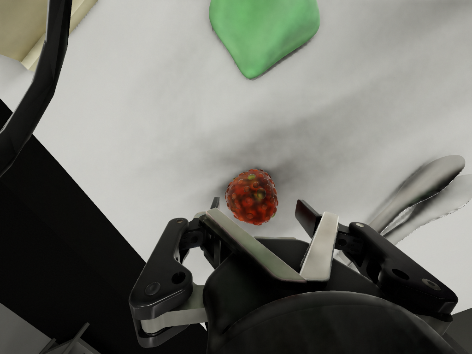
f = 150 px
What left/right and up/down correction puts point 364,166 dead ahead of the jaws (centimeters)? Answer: 16.2 centimeters to the right, then 3.1 centimeters up.
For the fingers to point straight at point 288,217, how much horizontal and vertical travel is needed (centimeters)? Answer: 5.9 centimeters to the right, then 5.0 centimeters down.
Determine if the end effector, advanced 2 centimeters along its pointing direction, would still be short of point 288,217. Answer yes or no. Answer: Yes.
